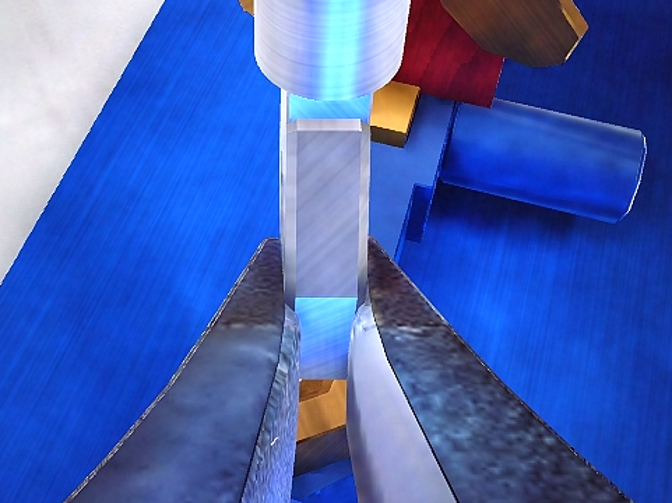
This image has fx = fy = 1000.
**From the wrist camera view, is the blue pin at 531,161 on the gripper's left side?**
No

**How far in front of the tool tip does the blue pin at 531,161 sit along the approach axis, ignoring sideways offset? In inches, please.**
Approximately 2.2 inches

